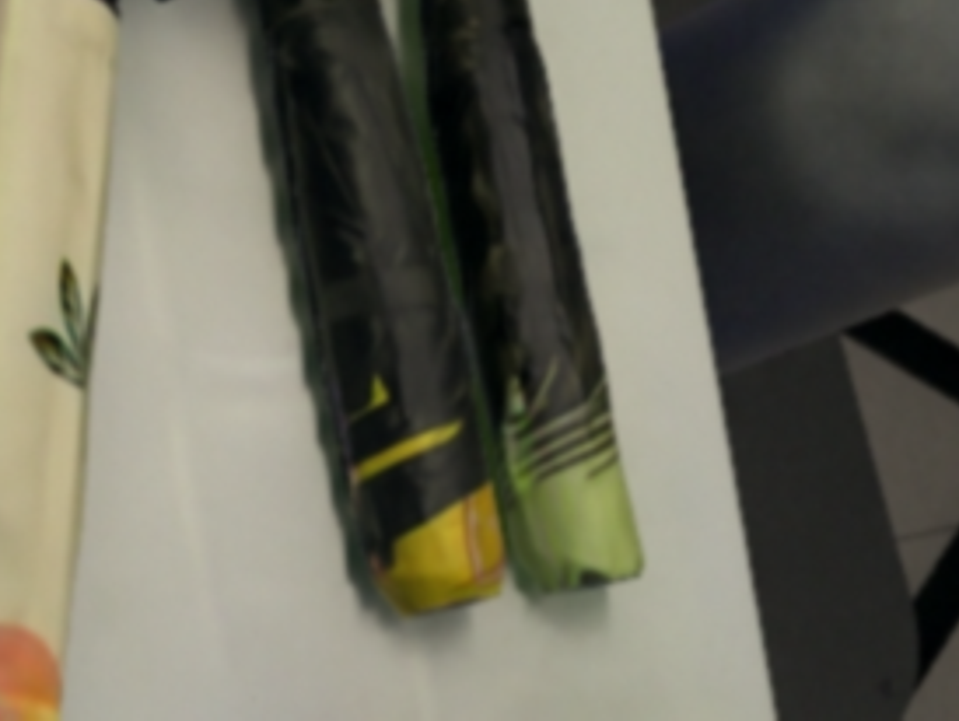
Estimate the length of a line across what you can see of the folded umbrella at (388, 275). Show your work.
Actual span: about 4.8 cm
Edges: (304, 291), (443, 265)
Apparent span = sqrt((443 - 304)^2 + (291 - 265)^2) = 141 px
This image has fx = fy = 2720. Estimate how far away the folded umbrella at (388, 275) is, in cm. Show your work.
Depth = focal length * actual span / apparent span = 2720 * 4.8 / 141 = 92.6 cm
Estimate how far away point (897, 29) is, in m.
1.061
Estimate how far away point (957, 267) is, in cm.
111.9
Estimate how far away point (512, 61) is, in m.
0.974
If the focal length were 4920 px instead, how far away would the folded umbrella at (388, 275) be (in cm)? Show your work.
Depth = focal length * actual span / apparent span = 4920 * 4.8 / 141 = 167.5 cm
